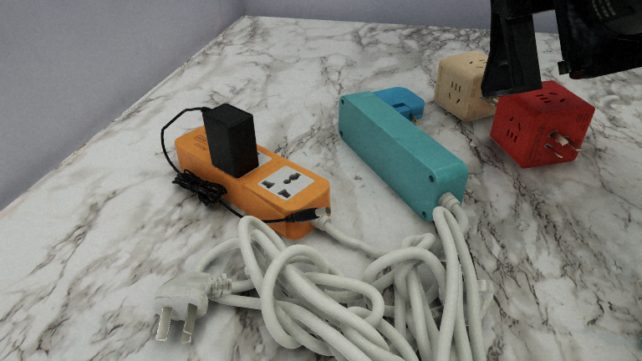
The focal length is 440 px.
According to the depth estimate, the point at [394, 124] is fifteen inches from the camera.
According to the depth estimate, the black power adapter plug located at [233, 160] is fourteen inches from the camera.
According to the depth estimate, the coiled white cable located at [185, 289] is eleven inches from the camera.
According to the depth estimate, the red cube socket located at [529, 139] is sixteen inches from the camera.
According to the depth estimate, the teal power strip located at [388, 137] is fifteen inches from the camera.
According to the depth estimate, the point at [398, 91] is twenty inches from the camera.
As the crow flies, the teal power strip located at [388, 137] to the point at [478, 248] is five inches.
